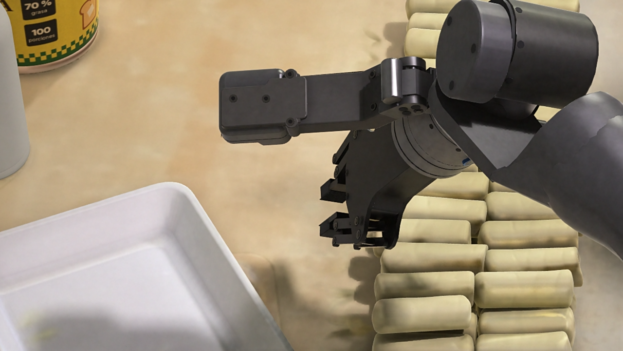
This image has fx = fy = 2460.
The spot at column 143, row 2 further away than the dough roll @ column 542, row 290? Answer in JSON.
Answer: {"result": true}
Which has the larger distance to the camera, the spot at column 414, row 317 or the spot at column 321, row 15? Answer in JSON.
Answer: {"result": "spot at column 321, row 15"}
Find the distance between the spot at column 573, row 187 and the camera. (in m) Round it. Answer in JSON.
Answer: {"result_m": 1.3}
